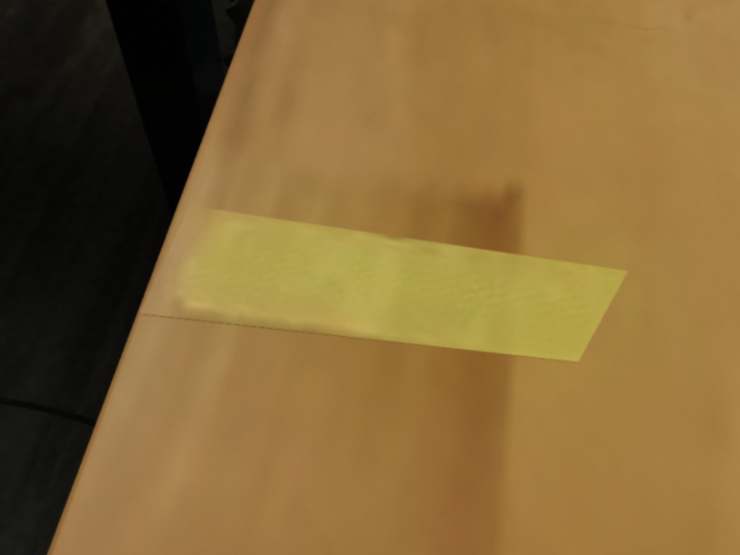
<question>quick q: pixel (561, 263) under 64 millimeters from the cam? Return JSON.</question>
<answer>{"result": false}</answer>
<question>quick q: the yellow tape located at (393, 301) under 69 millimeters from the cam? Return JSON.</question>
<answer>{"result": false}</answer>
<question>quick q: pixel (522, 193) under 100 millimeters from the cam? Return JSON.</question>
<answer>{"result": false}</answer>
